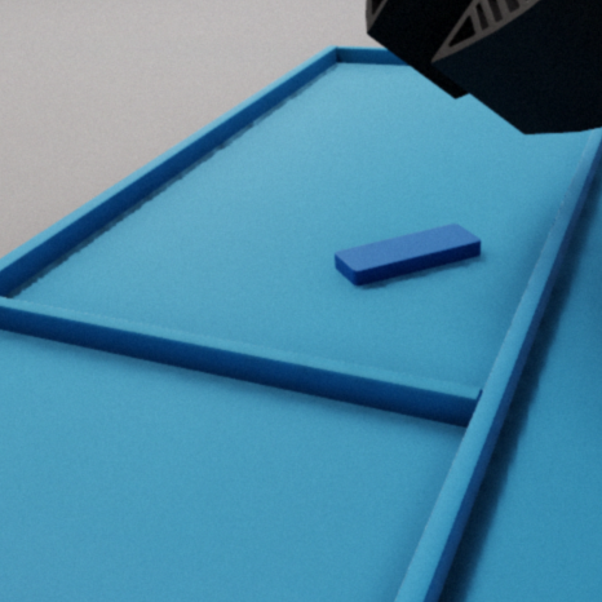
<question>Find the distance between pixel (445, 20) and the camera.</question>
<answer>roughly 146 mm</answer>
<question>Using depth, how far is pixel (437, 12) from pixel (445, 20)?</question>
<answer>roughly 2 mm</answer>
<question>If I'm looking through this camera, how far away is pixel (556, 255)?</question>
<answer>roughly 142 mm</answer>
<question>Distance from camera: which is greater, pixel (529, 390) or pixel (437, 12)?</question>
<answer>pixel (437, 12)</answer>
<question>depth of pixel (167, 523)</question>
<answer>roughly 100 mm</answer>
